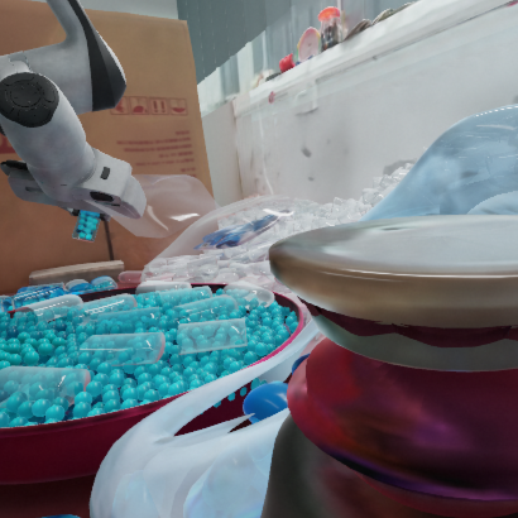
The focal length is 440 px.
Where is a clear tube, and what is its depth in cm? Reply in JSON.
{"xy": [201, 331], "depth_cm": 34.4}
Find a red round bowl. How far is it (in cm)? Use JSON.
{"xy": [82, 440], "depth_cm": 24.7}
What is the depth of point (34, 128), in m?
0.521
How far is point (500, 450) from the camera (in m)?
0.050
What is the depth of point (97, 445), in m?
0.250
